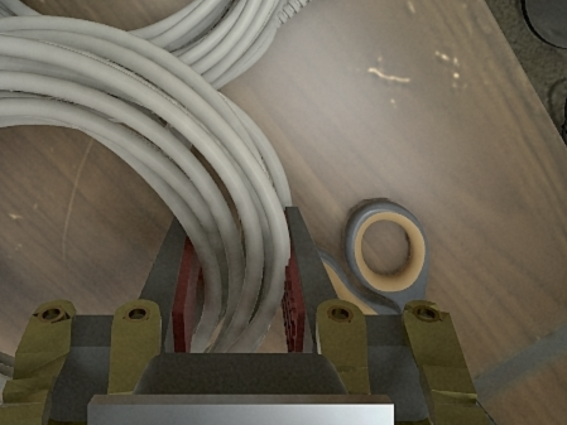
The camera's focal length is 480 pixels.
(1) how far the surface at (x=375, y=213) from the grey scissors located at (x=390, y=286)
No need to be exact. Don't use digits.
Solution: four centimetres
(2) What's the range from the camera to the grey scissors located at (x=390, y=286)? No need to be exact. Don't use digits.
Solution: twenty-six centimetres
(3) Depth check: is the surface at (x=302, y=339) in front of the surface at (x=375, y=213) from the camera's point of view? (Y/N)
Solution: Y
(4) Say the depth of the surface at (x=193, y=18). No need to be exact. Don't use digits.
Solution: eighteen centimetres
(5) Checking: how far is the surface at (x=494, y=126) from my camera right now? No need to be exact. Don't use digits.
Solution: twenty-five centimetres
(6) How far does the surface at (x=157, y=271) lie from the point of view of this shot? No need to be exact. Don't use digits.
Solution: thirteen centimetres
